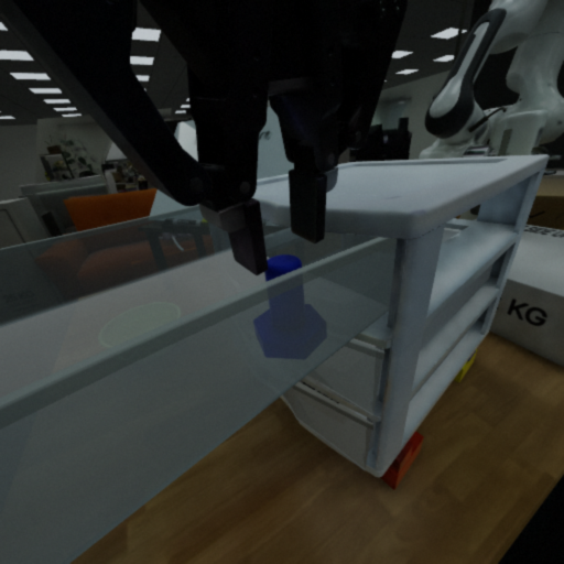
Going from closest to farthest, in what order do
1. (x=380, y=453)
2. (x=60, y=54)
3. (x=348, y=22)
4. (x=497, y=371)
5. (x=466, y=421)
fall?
1. (x=60, y=54)
2. (x=348, y=22)
3. (x=380, y=453)
4. (x=466, y=421)
5. (x=497, y=371)

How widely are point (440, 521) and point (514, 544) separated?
2.829ft

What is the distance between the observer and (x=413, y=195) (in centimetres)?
16.9

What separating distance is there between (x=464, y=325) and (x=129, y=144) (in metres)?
0.342

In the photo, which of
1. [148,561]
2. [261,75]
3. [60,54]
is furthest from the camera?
[148,561]

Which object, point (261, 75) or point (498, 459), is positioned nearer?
point (261, 75)

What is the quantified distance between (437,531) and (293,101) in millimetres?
377

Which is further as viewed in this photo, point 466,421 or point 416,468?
point 466,421

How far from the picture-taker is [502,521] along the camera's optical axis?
250 millimetres

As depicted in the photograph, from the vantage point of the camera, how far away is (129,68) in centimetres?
6.1

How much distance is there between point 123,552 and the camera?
0.841ft

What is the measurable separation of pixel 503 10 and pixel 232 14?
0.854m

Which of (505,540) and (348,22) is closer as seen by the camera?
(348,22)

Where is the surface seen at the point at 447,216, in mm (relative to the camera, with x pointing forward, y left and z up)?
(154, -99, 39)

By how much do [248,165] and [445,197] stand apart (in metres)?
0.126

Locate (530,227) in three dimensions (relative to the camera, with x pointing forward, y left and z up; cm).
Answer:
(63.8, -61.8, 13.6)

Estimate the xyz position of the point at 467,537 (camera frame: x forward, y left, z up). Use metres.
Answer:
(0.243, -0.176, -0.242)

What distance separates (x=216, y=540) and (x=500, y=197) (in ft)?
1.700

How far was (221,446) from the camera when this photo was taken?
34.1 centimetres

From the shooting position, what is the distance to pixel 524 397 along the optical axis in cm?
36.2

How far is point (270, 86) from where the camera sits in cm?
8.8

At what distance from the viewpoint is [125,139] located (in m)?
0.068

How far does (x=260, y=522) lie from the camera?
0.267m
